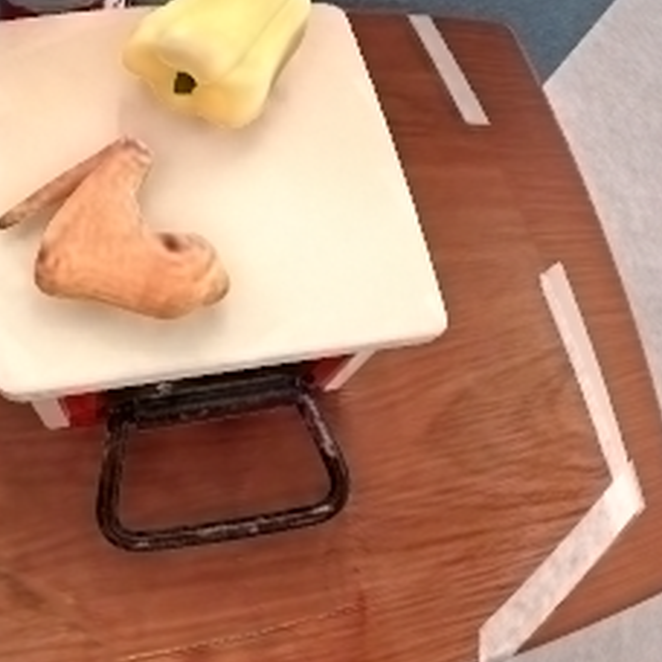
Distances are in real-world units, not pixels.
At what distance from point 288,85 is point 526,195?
20.1cm

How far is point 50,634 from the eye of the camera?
24.1 cm

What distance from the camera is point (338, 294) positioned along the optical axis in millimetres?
215

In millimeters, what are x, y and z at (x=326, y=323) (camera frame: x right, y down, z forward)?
(-1, -2, 211)

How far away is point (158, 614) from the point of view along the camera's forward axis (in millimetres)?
257

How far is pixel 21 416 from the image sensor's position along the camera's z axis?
0.876ft

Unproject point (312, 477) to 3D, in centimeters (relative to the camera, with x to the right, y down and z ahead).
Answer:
(-0.8, 6.6, 29.6)

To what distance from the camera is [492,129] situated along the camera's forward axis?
0.40 m

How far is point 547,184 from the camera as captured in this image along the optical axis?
39.8 cm

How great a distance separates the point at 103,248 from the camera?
0.18 meters

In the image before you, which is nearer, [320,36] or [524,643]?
[320,36]

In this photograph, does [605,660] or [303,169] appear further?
[605,660]

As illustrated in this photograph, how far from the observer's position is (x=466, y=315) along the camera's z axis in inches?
13.69

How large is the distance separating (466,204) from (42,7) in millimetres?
245

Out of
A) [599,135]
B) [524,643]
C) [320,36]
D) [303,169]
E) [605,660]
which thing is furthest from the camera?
[599,135]

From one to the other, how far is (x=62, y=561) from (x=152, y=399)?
8.7 cm

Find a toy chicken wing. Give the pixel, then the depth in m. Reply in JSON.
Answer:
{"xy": [85, 254], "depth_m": 0.175}

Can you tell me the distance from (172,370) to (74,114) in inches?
3.87
